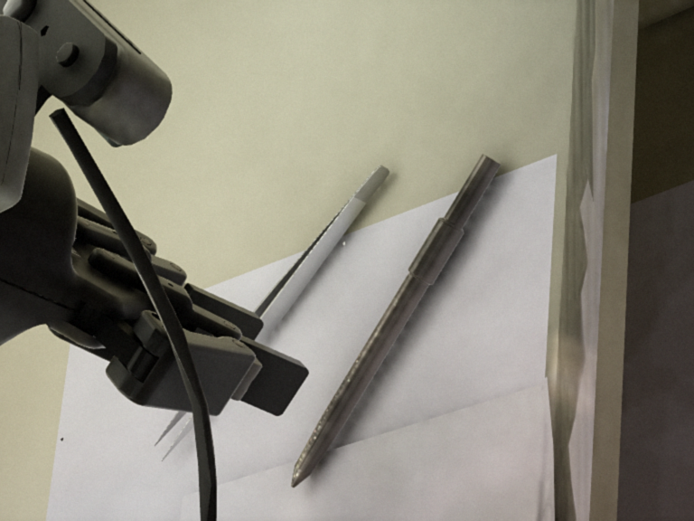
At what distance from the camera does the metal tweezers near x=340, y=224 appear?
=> About 1079 mm
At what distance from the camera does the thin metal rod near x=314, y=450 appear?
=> About 1032 mm
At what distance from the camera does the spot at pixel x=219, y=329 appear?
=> About 978 mm
